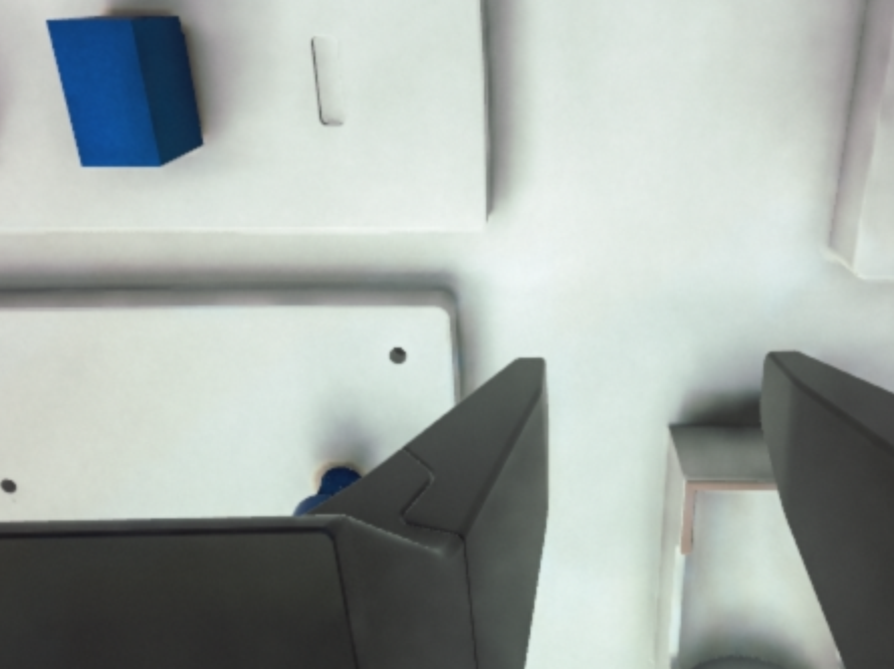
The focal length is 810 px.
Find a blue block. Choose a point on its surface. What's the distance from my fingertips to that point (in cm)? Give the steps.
Where the fingertips would meet: pixel (653, 391), depth ~ 11.2 cm
Blue block: pixel (119, 121), depth ~ 12.0 cm
Forward = object depth - fingertip depth = 12.0 - 11.2 = 0.8 cm
Right of the fingertips ~ -7.8 cm
Down from the fingertips ~ -3.9 cm
Distance = sqrt(forward**2 + right**2 + down**2) = sqrt(0.8**2 + (-7.8)**2 + (-3.9)**2) = 8.8 cm
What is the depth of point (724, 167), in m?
0.148
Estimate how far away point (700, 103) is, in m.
0.144
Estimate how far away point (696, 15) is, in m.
0.138
